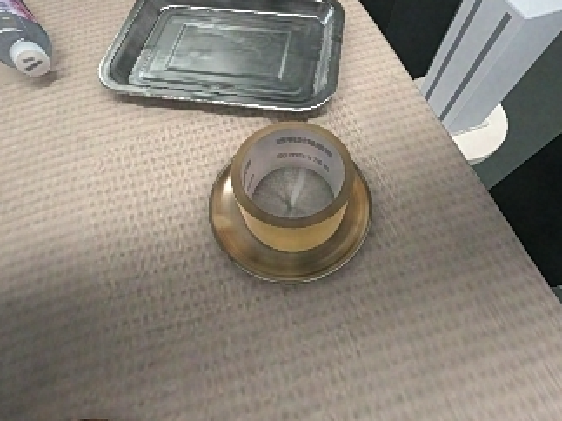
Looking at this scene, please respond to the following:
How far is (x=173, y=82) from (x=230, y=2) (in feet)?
0.459

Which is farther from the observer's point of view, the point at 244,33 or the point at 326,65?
the point at 244,33

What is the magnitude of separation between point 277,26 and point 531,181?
35.9cm

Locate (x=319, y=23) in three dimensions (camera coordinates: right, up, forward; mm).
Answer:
(48, 233, 371)

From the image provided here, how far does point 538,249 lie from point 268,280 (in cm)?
35.3

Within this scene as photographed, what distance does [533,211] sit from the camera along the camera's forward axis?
364 mm

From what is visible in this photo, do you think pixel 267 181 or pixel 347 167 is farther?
pixel 267 181

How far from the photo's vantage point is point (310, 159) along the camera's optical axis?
0.272 meters

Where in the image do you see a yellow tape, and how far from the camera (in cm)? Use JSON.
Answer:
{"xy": [308, 153], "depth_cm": 26.5}

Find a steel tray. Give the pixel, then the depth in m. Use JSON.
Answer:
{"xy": [301, 30], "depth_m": 0.365}

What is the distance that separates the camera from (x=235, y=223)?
10.63 inches

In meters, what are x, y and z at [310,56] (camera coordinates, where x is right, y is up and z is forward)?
(0.034, 0.180, 0.348)

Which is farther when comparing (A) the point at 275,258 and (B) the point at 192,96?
(B) the point at 192,96

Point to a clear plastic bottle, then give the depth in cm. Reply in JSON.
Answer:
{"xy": [7, 20], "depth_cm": 31.2}

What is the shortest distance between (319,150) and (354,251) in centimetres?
8.7

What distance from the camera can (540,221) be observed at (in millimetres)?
359

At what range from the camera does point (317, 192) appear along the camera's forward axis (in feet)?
0.916

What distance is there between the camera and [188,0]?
1.271 ft

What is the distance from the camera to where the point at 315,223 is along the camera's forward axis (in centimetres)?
20.6

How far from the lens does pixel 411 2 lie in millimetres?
529
